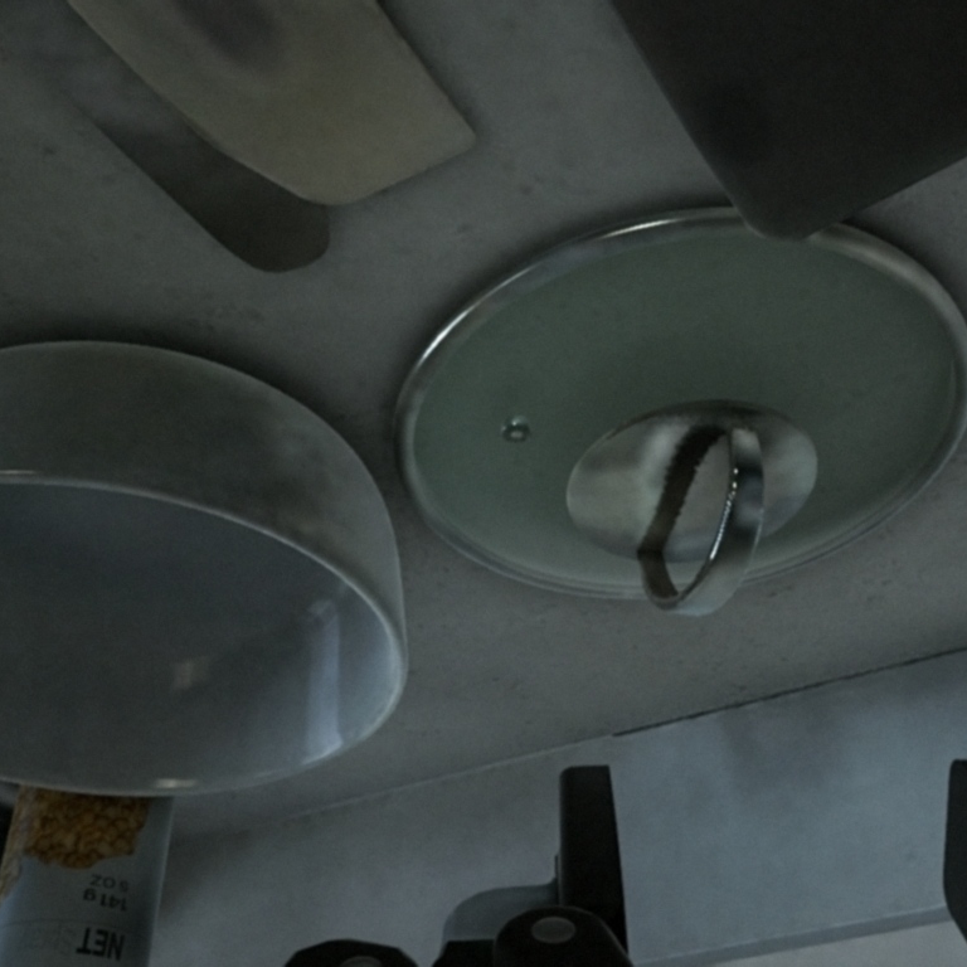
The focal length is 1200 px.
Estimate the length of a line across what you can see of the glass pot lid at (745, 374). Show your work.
Actual size ≈ 17.4 cm
Edge pixels: (430, 526), (939, 282)
Apparent size = √((939 - 430)² + (526 - 282)²) = 564 px
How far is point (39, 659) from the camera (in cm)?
42.5
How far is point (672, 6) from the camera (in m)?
0.228
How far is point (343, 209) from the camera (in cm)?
30.8
